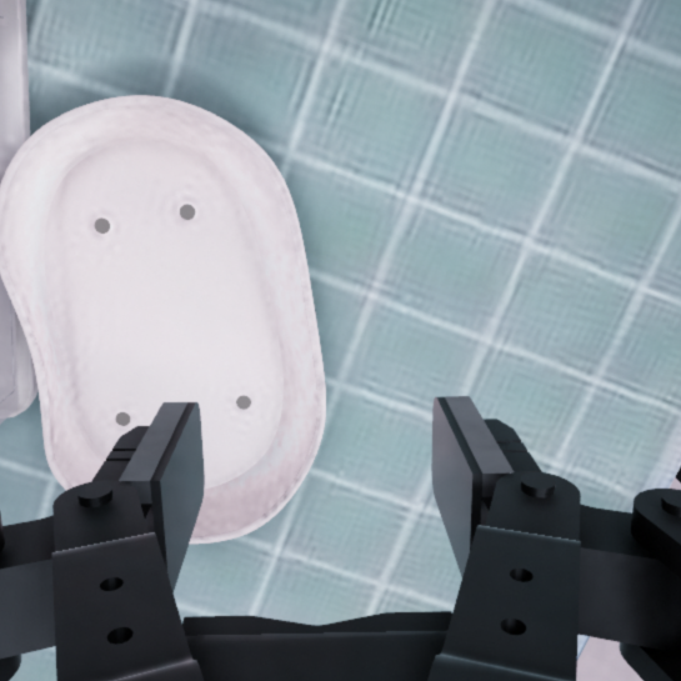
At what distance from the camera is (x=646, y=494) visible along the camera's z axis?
0.11 m

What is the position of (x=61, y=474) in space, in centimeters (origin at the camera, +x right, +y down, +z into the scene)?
(-10.4, 5.0, 27.8)

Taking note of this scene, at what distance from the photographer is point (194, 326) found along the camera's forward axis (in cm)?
28.5

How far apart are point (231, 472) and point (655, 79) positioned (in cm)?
21.6

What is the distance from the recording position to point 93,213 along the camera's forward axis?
271 mm

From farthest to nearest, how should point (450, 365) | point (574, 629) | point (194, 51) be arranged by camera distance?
1. point (450, 365)
2. point (194, 51)
3. point (574, 629)

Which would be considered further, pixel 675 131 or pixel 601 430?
pixel 601 430

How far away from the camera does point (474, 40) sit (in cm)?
26.2

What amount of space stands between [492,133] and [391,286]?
67 millimetres

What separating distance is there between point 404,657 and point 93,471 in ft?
0.77

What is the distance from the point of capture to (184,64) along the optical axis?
0.26 meters

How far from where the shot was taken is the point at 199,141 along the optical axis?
0.26 metres

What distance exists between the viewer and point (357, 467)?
307 millimetres

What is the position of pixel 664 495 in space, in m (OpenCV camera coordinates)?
(0.045, 0.022, 0.107)

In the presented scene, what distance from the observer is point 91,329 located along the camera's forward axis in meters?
0.28

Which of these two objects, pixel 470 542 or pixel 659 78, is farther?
pixel 659 78

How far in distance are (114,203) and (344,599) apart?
0.618 feet
